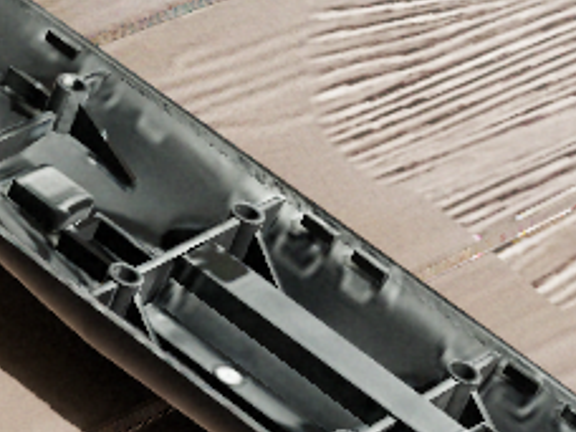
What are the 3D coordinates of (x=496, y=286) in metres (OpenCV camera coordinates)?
(0.027, 0.009, 0.520)

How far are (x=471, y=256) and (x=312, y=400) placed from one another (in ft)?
0.22

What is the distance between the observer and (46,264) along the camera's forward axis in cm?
46.1

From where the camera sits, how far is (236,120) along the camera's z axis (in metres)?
0.53

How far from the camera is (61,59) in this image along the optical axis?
504 mm

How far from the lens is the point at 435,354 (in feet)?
1.59

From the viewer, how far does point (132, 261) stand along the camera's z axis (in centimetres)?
48.7

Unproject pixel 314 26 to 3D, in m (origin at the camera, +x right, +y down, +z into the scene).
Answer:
(0.004, -0.027, 0.558)

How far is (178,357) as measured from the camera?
46.9cm

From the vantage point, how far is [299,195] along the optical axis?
1.617 ft

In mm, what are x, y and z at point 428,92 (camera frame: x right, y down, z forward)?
(19, -17, 554)

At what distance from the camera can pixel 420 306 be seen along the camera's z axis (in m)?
0.49

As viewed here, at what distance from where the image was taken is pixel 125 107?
1.643 ft
